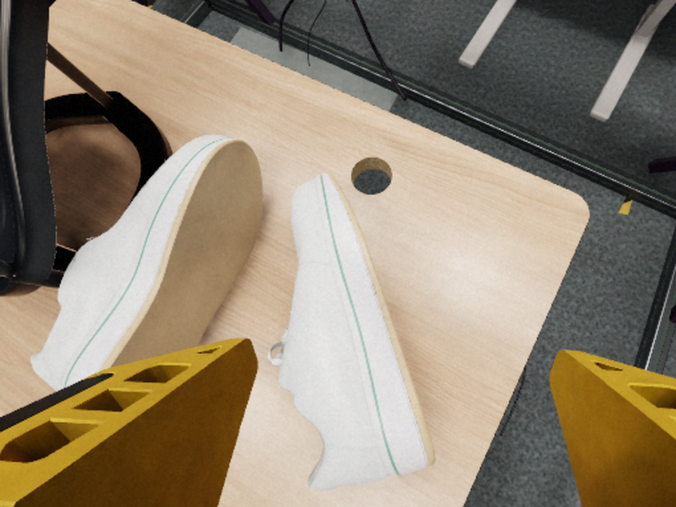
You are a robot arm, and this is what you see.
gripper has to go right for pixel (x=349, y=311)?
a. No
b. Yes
a
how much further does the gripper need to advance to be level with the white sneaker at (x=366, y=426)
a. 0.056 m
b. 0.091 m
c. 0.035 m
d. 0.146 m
a
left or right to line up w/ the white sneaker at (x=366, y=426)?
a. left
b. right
a
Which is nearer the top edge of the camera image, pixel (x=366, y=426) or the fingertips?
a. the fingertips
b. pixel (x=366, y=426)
a
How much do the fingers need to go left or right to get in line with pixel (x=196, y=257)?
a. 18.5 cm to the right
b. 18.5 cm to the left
b
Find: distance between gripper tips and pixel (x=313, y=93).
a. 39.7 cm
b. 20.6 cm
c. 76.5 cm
a
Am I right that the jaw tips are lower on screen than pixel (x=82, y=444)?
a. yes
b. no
b
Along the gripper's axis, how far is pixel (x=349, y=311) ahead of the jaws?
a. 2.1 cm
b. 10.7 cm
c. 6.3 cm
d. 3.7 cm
b
